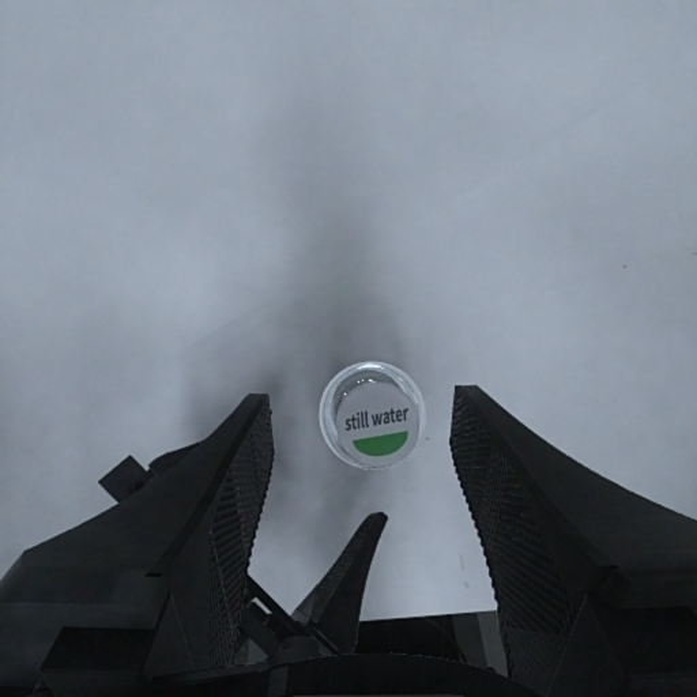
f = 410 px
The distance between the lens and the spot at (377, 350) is 33 centimetres.
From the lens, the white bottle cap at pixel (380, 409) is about 15 centimetres away.
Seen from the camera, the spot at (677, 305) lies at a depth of 33 centimetres.
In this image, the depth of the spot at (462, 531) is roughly 32 centimetres.
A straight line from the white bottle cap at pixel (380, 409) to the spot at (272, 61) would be 36 centimetres long.
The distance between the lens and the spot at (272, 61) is 37 centimetres.
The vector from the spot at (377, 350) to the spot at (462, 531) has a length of 15 centimetres.
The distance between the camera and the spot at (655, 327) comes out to 33 centimetres.
